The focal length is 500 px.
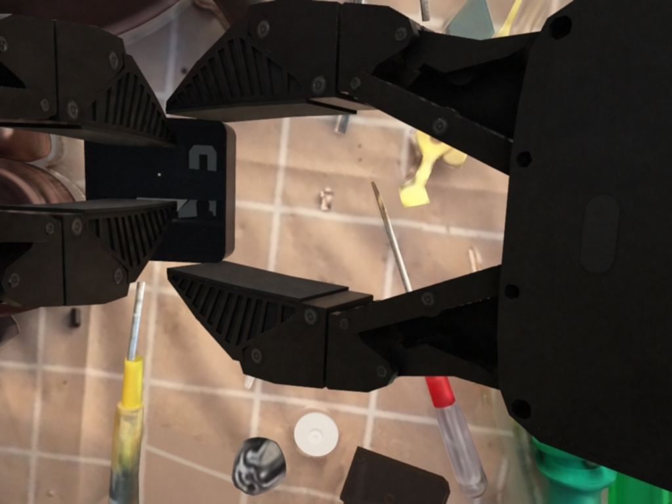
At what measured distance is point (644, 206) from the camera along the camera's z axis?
0.261 feet

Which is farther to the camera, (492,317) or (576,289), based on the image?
(492,317)

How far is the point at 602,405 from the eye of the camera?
0.086 meters

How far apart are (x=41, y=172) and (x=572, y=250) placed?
0.182 meters

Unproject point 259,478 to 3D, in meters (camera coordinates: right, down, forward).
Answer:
(-0.033, 0.097, 0.216)

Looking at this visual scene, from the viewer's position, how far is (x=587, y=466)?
0.189 meters

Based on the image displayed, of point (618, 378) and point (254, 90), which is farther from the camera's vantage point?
point (254, 90)

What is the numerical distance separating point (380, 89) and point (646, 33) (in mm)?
59

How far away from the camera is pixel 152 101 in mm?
175

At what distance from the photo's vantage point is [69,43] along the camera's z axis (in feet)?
0.417

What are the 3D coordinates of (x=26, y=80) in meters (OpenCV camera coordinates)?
(-0.069, -0.038, 0.112)

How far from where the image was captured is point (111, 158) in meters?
0.200

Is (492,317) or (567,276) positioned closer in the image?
(567,276)

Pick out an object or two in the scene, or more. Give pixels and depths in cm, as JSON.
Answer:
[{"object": "yellow collared screwdriver", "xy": [132, 385], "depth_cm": 21.0}, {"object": "red collared screwdriver", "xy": [452, 415], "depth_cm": 20.2}, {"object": "small white disc", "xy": [312, 429], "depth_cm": 21.7}]

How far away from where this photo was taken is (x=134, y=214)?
0.545 feet

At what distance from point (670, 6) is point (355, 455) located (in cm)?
19.1

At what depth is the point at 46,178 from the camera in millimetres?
184

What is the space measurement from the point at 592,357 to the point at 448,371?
0.042 m
